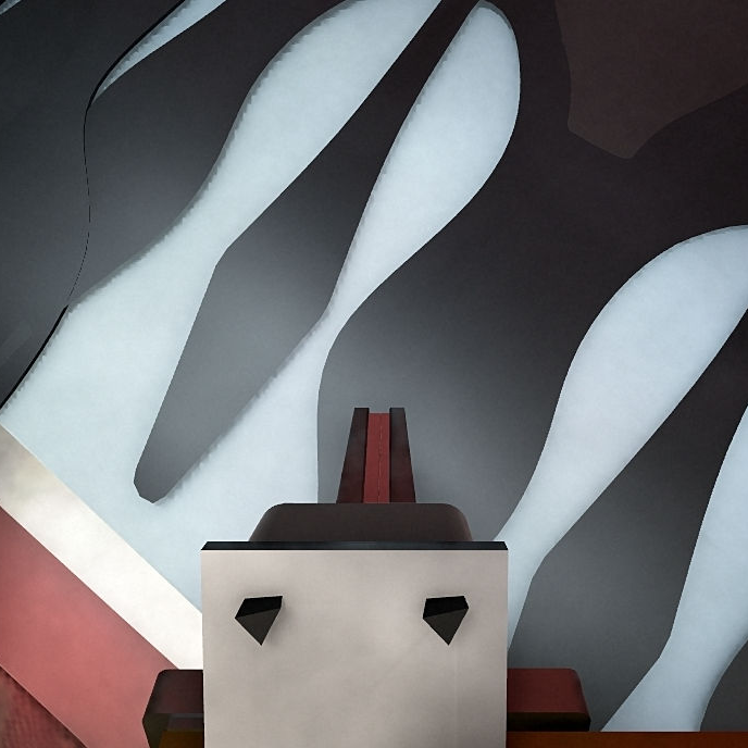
Before grasping the surface at [239, 507], what lateral and vertical alignment move is needed? Round it. Don't use digits.
Answer: Left four centimetres, then down three centimetres.
Determine if the end effector, advanced 5 centimetres along its pointing direction, would still be short of the surface at [744, 167]. (Y/N)
Answer: Y.
Using the camera on my hand, how far up or down is the surface at [744, 167] from where I point? Round it. Don't use digits.
Answer: Up five centimetres.
Could you estimate how far the surface at [239, 507] is from the camera? Round it. Don't use digits.
Answer: Eighteen centimetres.
